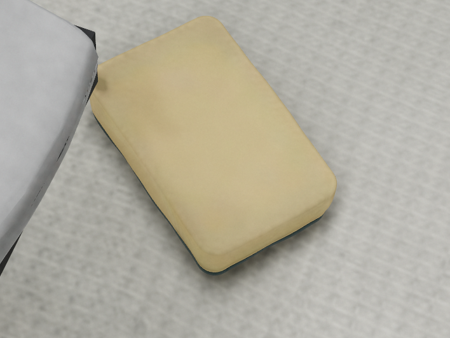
Query: What is the maximum extent of the yellow sponge, in centimetres? Tell me briefly.
Result: The longest measurement of the yellow sponge is around 11.7 cm.
Query: Width of the yellow sponge please. (Unit: centimetres) Tell me briefly.
Result: The true width of the yellow sponge is 7.6 cm.
Query: Estimate depth: the yellow sponge. (Unit: centimetres) Tell me briefly.
Result: The yellow sponge is at a depth of 60.0 cm.
